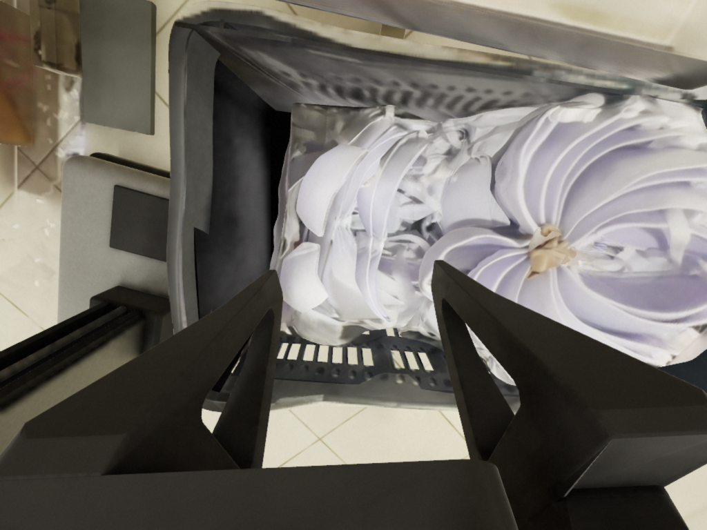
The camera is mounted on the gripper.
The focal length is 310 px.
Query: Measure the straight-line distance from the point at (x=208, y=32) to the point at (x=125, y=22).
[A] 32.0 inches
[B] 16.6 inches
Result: A
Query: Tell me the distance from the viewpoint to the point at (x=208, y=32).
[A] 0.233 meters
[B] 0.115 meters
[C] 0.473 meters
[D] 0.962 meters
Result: A
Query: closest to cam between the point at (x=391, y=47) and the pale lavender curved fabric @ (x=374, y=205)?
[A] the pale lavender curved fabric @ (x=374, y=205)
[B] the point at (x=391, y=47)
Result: B
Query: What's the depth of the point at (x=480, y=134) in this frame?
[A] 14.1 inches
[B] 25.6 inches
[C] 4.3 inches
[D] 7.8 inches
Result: A
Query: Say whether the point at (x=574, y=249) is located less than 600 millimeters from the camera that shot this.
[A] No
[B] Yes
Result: B
